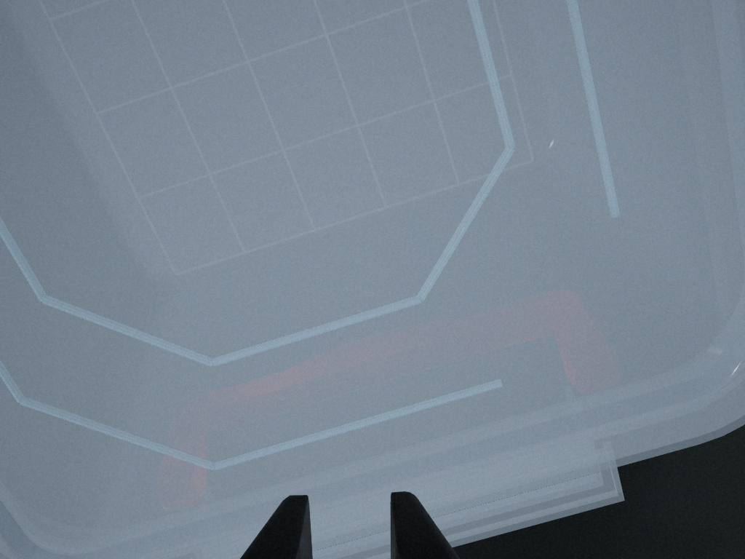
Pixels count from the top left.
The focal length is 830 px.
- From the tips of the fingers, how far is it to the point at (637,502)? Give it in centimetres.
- That's about 18.1 centimetres.
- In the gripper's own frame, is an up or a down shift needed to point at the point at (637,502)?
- In the gripper's frame, pointing straight at the point at (637,502) requires the gripper to move down.
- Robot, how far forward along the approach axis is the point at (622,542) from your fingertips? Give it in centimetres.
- Approximately 12.0 centimetres.
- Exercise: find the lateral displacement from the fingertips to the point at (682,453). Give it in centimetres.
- Should be 10.3 centimetres right.
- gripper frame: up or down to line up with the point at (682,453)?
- Move the gripper down.
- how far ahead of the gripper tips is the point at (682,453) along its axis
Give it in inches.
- Something like 4.7 inches.
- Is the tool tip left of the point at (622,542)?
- yep
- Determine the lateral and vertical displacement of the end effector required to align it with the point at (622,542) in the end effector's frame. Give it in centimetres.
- The gripper should go 8.9 centimetres right and 11.8 centimetres down.
